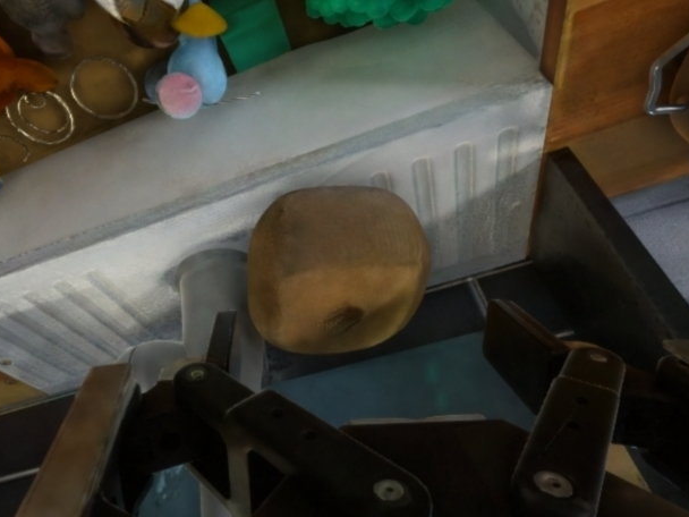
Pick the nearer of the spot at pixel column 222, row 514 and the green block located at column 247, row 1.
Pretty sure it's the spot at pixel column 222, row 514.
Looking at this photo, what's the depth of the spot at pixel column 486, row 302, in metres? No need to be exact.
Maybe 0.27 m.
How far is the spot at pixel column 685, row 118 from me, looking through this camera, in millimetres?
201 mm or so.
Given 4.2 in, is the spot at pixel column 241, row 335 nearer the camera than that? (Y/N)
N
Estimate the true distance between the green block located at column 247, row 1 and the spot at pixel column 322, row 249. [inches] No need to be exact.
Roughly 5 in.
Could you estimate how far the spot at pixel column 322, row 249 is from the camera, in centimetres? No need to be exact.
It's about 17 cm away.
